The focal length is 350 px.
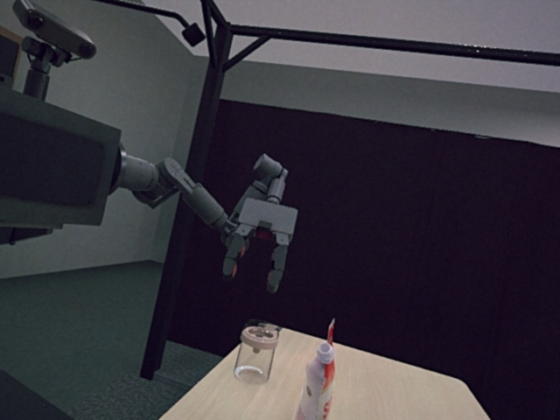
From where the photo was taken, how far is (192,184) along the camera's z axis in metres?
1.133

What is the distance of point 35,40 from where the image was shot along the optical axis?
2.346 ft

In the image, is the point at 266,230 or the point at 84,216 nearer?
the point at 84,216

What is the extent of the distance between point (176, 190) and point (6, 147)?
1.648 feet

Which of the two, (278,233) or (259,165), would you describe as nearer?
(278,233)

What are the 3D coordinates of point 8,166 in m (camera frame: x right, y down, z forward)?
(-0.504, -0.080, 0.643)

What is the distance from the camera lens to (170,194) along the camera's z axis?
111.4 cm

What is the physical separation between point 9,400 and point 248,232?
817 mm

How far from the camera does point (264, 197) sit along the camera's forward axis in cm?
124.5

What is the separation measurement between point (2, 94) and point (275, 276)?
70.9cm

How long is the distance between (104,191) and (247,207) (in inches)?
16.72

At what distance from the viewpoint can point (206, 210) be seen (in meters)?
1.121

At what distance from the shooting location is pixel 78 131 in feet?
2.470

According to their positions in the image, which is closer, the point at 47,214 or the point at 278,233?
the point at 47,214

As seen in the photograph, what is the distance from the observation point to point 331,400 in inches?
19.40

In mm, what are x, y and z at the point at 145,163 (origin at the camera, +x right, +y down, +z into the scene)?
(-392, -137, 1012)

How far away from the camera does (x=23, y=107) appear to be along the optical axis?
0.650 m

